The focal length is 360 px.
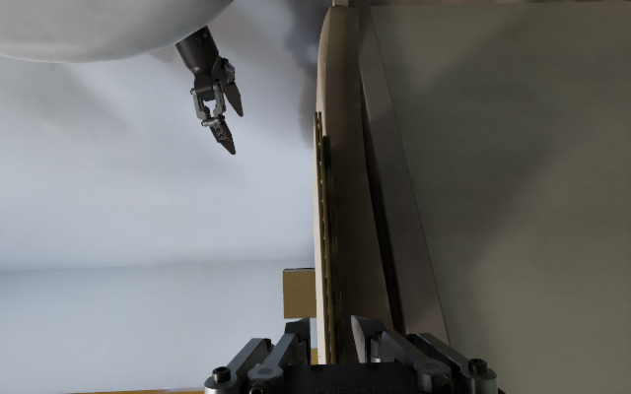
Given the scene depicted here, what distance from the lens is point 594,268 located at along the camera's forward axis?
34.3 cm

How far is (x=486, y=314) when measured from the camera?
31.8cm

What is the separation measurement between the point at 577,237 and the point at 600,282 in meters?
0.047

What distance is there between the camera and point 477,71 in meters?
0.514

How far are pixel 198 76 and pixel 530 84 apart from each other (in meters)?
0.454

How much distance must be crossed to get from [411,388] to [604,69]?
0.611 m

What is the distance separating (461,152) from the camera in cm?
42.6

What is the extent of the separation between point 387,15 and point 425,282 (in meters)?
0.469

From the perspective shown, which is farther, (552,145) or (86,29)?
(552,145)

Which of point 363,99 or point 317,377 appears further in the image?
point 363,99

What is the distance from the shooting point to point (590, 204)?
38.4cm

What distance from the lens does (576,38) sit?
0.560 meters

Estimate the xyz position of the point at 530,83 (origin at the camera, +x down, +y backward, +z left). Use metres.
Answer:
(-0.158, -0.499, -0.299)

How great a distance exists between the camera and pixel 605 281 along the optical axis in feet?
1.101

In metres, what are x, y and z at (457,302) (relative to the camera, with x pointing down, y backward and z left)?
(0.095, -0.324, -0.128)

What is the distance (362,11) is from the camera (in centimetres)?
58.6
